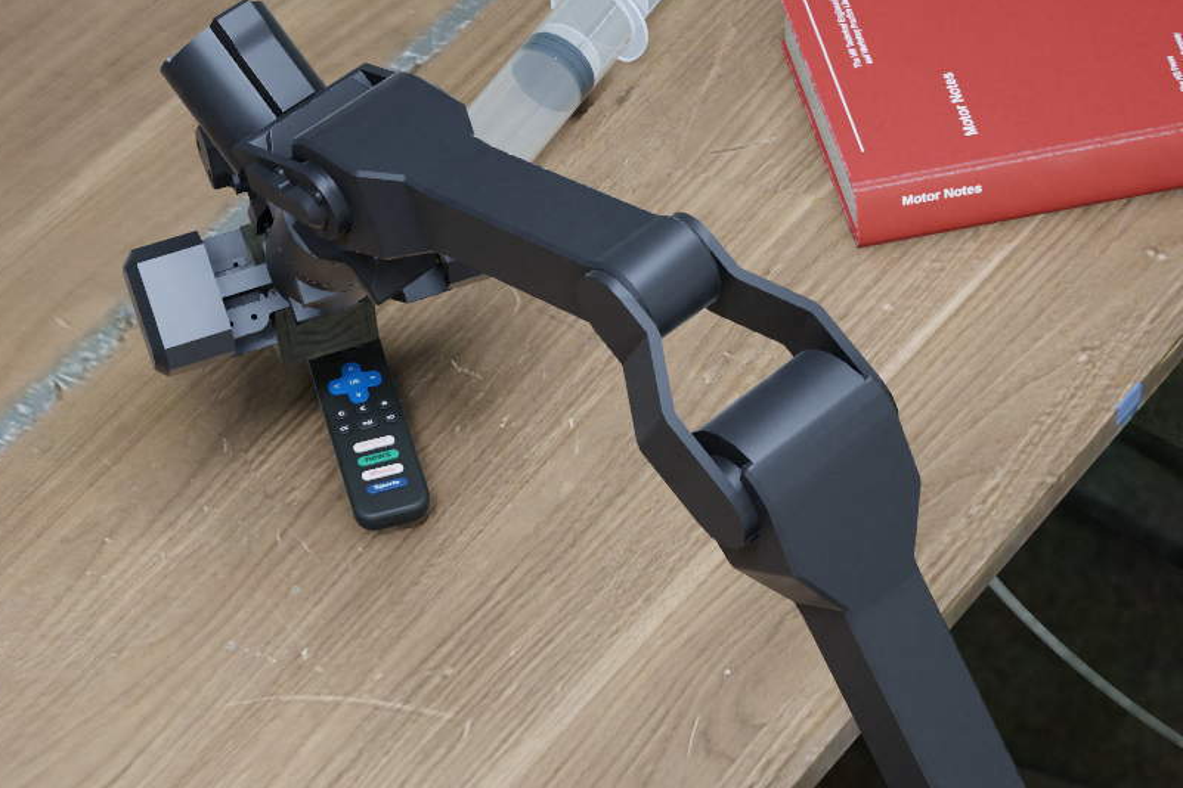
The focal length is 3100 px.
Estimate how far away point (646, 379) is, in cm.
118.0
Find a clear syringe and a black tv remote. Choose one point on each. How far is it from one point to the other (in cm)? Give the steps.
Clear syringe: at (578, 49), depth ≈ 174.5 cm
Black tv remote: at (381, 431), depth ≈ 160.5 cm
Difference across the image ≈ 23.8 cm
Depth difference = 174.5 − 160.5 = 14.0 cm
Distance = √(difference across the image² + depth difference²) = √(23.8² + 14.0²) = 27.6 cm
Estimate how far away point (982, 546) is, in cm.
154.7
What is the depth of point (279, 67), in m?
1.377
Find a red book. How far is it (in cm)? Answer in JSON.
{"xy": [914, 142], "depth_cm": 168.6}
